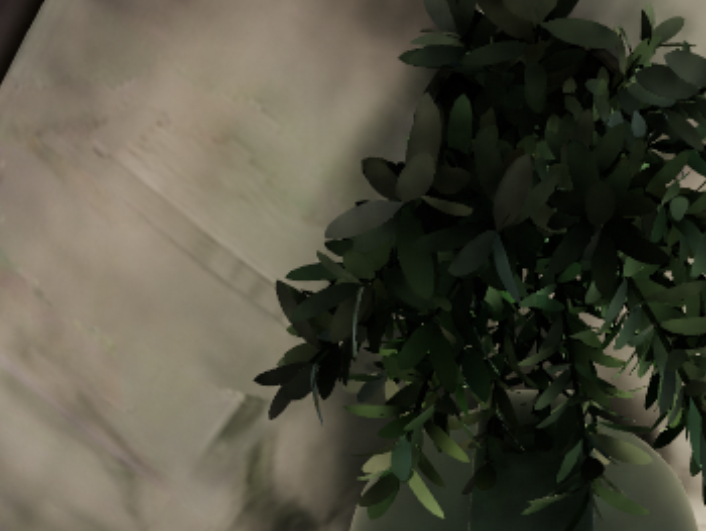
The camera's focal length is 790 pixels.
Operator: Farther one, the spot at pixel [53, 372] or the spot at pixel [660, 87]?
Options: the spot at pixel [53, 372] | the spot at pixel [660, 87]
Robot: the spot at pixel [53, 372]
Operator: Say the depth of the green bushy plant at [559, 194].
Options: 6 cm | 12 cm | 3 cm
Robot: 12 cm
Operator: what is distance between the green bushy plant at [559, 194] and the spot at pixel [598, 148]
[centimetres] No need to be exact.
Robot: 2 cm
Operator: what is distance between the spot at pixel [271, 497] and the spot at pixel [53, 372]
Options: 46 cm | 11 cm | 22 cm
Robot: 11 cm
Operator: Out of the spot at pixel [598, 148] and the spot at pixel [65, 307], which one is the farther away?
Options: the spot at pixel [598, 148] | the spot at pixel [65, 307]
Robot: the spot at pixel [65, 307]
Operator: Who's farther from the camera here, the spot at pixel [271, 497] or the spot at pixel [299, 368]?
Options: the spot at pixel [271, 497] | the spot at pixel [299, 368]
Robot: the spot at pixel [271, 497]
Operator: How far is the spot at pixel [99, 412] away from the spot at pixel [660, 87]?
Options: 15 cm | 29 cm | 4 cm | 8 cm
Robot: 29 cm
